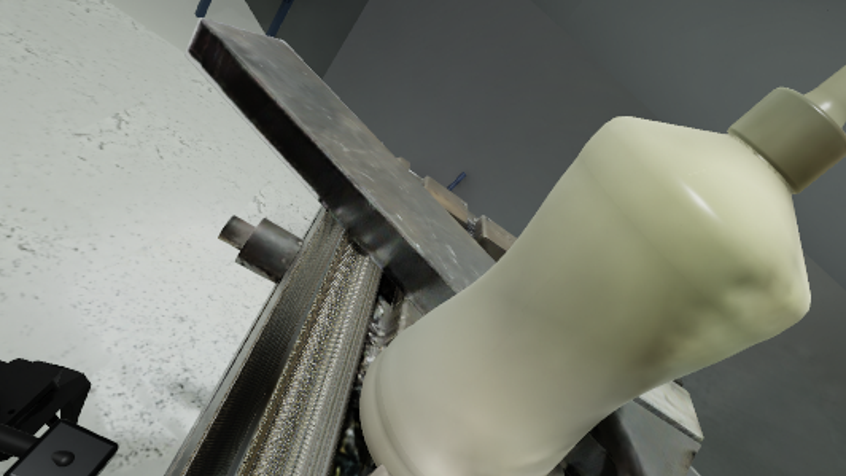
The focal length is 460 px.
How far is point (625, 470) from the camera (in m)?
0.214
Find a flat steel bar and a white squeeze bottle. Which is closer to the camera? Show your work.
Flat steel bar: pixel (333, 155), depth ~ 25.2 cm
White squeeze bottle: pixel (649, 239), depth ~ 11.4 cm
Compare the depths: 11.4 < 25.2
Closer: white squeeze bottle
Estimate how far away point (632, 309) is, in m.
0.121
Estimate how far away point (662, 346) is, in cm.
12.4
